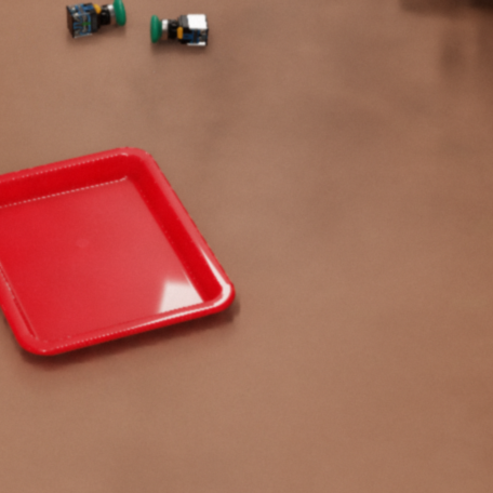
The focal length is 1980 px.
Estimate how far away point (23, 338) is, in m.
2.223
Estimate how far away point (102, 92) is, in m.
2.648
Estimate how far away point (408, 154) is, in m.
2.551
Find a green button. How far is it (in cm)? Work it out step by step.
Location: (189, 30)
Edge pixels: (150, 29), (208, 29)
Size in the image = 208 − 150 = 58 px
Actual size ≈ 8.0 cm
Distance from the camera = focal length × actual size / size in the image = 1980 × 8.0 / 58 = 273.1 cm
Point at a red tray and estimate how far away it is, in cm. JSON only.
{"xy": [52, 244], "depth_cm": 239.6}
